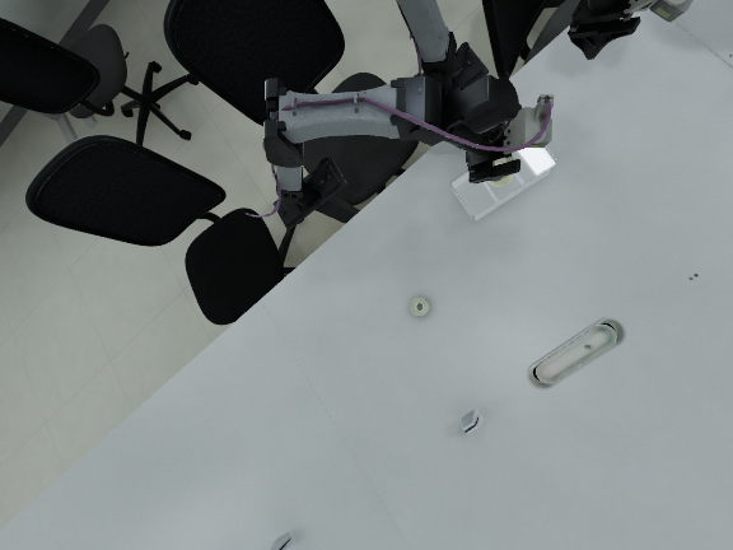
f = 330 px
How far from the camera would you say the cable slot cover at (588, 350) is? Use cm. Number only. 69.6
What is the distance between the camera and the black chair at (238, 271)? Use cm. Number only. 147.2
Could you check which is nearer to the camera, point (458, 514) or point (663, 186)? point (663, 186)
